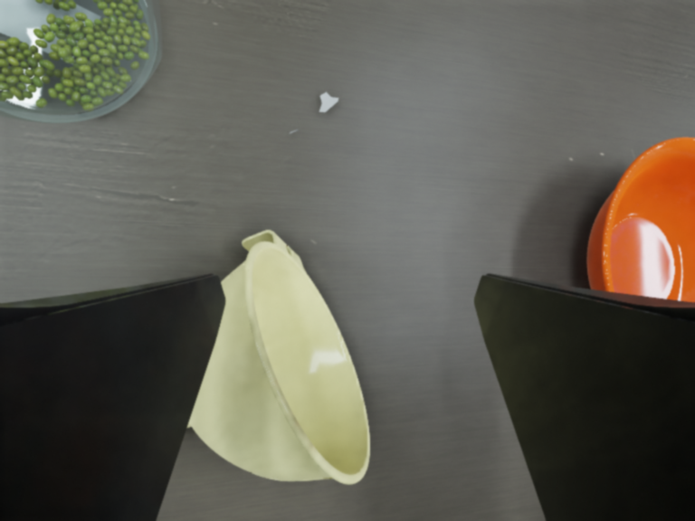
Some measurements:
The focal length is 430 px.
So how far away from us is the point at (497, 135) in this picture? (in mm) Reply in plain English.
The distance from the camera to the point at (497, 135) comes out to 318 mm.

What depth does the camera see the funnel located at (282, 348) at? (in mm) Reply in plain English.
Along the camera's viewing axis, the funnel located at (282, 348) is 259 mm out.

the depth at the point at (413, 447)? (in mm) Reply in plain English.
The point at (413, 447) sits 283 mm from the camera.

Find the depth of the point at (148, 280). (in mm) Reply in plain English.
Looking through the camera, the point at (148, 280) is about 240 mm away.

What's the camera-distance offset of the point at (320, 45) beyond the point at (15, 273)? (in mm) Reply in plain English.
Seen from the camera, the point at (320, 45) lies further off than the point at (15, 273) by about 58 mm.

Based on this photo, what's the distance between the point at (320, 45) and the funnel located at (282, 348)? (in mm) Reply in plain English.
The estimated distance from the funnel located at (282, 348) to the point at (320, 45) is 195 mm.

